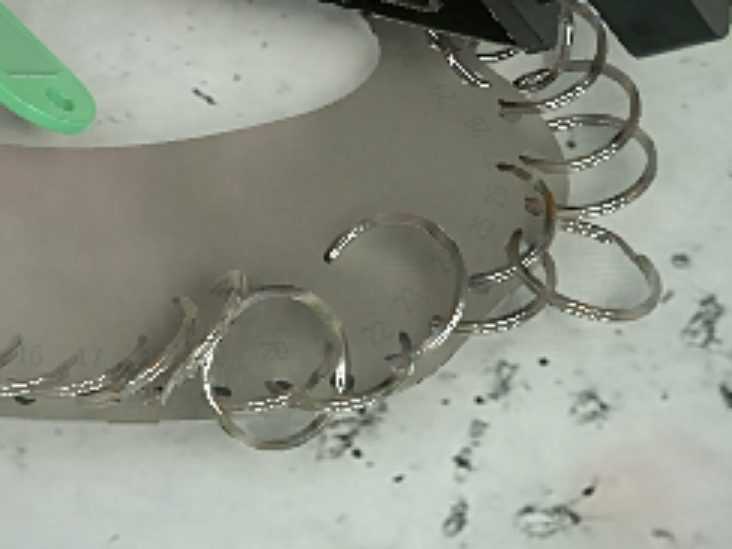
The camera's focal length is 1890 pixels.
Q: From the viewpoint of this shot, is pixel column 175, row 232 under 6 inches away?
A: No
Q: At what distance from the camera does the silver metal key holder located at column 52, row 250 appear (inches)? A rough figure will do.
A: Roughly 11 inches from the viewpoint.
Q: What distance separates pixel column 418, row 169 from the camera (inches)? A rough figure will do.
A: I'd say 12 inches.
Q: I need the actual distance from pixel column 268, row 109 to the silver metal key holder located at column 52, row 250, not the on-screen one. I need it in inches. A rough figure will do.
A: Approximately 2 inches.
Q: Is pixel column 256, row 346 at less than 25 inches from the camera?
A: Yes
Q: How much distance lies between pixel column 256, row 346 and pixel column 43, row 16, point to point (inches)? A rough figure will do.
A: It's about 3 inches.
